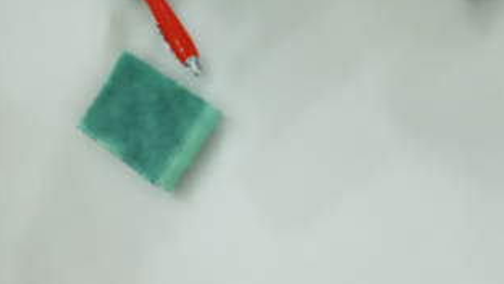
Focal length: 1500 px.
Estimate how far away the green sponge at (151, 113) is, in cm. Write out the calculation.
Actual size ≈ 6.0 cm
Endpoints: (121, 159), (174, 80)
Apparent size = sqrt((174 - 121)^2 + (159 - 80)^2) = 95 px
Distance = focal length * actual size / apparent size = 1500 * 6.0 / 95 = 94.7 cm
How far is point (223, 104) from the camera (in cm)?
94.6
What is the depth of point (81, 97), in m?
1.01
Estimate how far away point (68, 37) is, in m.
1.04
